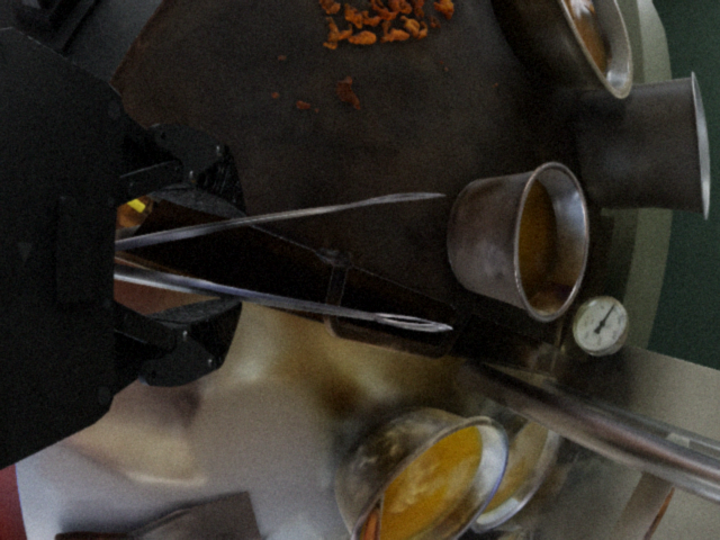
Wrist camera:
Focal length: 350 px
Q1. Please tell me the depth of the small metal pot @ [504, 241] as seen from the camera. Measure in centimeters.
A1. 28.4 cm.

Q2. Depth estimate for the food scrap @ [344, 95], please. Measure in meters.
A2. 0.273 m.

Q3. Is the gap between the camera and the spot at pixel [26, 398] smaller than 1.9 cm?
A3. No.

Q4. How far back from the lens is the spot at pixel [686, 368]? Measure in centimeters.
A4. 45.2 cm.

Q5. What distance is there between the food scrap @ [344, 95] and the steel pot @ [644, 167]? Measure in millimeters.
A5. 459 mm.

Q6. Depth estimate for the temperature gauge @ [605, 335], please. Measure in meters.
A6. 0.421 m.

